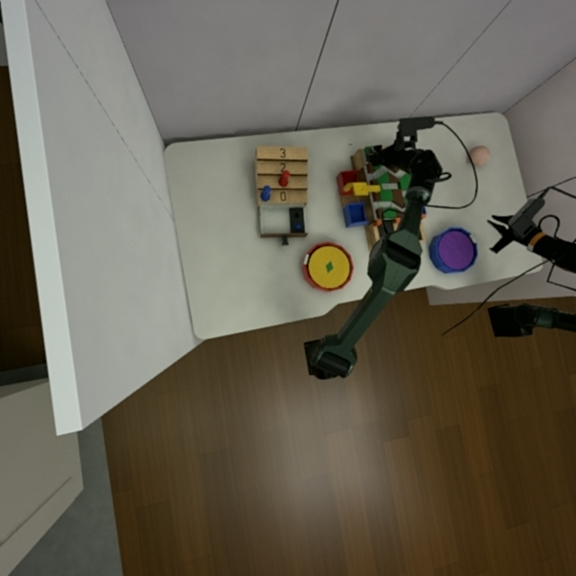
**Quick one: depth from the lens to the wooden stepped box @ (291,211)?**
approximately 945 millimetres

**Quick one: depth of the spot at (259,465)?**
approximately 1586 millimetres

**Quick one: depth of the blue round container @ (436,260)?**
approximately 1008 millimetres

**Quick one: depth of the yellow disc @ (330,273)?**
approximately 929 millimetres

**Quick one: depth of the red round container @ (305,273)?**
approximately 918 millimetres

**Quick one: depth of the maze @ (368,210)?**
approximately 1007 millimetres

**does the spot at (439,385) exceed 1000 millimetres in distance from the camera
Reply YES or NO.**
YES

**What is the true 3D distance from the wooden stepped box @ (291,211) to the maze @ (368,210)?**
approximately 259 millimetres

